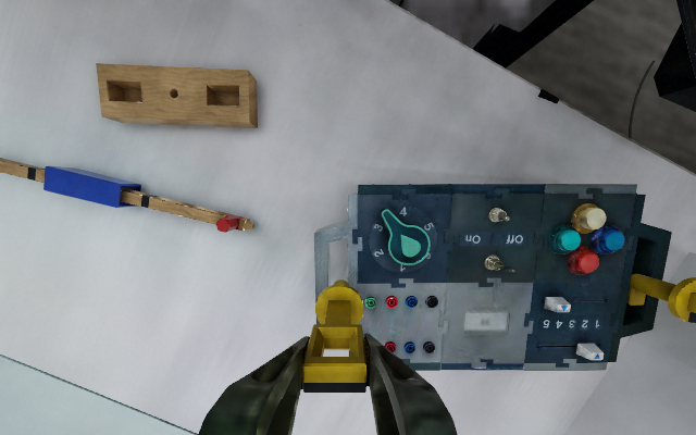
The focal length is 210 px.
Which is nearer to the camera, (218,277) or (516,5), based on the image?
(218,277)

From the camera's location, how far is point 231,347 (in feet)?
1.130

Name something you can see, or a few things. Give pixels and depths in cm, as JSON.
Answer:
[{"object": "blue rectangular sleeve", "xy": [91, 185], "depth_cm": 27.5}, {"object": "block", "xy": [234, 98], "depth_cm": 29.0}, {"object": "yellow support", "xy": [327, 375], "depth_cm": 11.9}, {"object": "bar", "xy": [171, 203], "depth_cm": 28.9}]

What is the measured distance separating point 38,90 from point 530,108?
0.685 metres

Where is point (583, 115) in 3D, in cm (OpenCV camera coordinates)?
(33.7, -14.5, 30.3)

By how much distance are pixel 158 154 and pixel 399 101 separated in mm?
353

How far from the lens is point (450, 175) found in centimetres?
31.2

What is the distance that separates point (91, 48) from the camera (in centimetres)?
28.6

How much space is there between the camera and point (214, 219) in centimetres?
29.3

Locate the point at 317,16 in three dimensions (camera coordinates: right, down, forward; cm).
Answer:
(-4.1, -26.8, 28.4)

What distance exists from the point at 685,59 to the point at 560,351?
321 mm

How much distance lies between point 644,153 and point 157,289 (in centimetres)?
76.1

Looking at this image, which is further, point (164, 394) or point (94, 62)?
point (164, 394)

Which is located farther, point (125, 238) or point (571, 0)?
point (571, 0)

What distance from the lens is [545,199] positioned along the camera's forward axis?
0.752 feet

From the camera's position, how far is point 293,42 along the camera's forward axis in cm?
28.7

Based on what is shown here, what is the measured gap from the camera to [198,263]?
1.069ft

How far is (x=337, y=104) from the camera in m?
0.298
